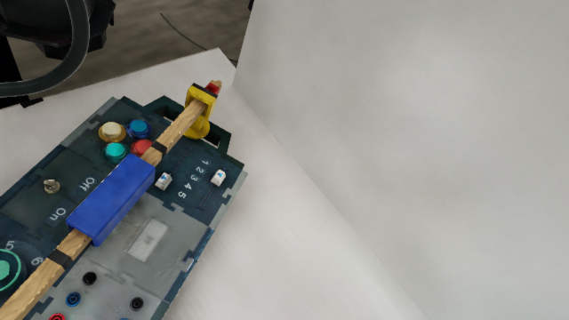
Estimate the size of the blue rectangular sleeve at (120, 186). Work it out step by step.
True span ≈ 9.4 cm
Edges: (82, 232), (143, 160)
Span in pixels = √((143 − 82)² + (232 − 160)²) = 94 px
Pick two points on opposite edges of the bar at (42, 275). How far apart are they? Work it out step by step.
True span ≈ 1.9 cm
Edges: (35, 269), (52, 284)
Span in pixels = √((52 − 35)² + (284 − 269)²) = 23 px
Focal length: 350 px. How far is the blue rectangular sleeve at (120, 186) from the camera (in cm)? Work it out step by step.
Depth = focal length × true span ÷ span in pixels = 350 × 9.4 ÷ 94 = 35.0 cm
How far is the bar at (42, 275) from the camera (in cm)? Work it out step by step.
Depth = focal length × true span ÷ span in pixels = 350 × 1.9 ÷ 23 = 28.9 cm
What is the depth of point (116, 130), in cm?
45.9
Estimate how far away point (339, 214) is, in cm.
63.8
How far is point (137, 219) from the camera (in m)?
0.421
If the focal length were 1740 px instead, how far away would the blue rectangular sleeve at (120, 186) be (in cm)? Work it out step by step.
Depth = focal length × true span ÷ span in pixels = 1740 × 9.4 ÷ 94 = 174.0 cm
